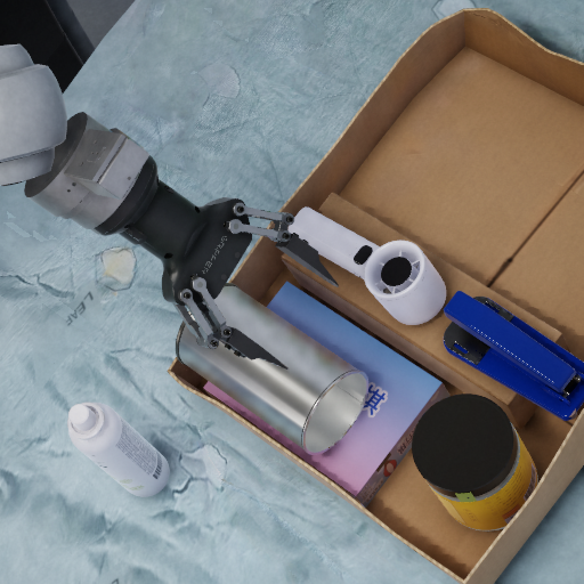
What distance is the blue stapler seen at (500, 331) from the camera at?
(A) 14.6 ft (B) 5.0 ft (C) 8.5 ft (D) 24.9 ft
(B)
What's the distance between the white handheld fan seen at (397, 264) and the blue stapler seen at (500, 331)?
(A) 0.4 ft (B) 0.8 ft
(A)
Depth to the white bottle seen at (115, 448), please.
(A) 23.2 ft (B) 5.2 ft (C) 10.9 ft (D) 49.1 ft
(B)
